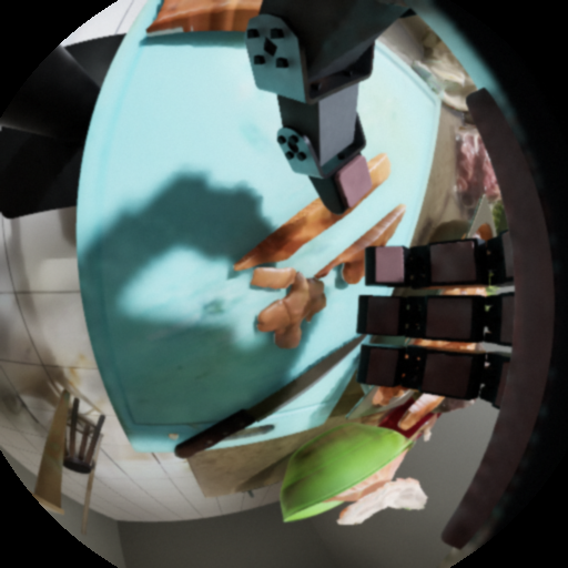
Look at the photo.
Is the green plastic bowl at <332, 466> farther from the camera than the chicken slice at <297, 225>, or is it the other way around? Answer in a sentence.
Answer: The green plastic bowl is more distant.
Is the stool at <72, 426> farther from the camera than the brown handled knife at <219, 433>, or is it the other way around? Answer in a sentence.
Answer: The stool is more distant.
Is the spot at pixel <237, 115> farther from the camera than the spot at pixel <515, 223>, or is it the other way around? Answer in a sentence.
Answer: The spot at pixel <237, 115> is more distant.
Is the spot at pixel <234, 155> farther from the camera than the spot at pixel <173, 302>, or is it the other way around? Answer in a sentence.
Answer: The spot at pixel <173, 302> is more distant.
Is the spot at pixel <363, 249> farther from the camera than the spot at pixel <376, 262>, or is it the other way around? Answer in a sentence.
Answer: The spot at pixel <363, 249> is more distant.
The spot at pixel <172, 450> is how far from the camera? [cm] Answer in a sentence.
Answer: Its depth is about 22.6 cm.
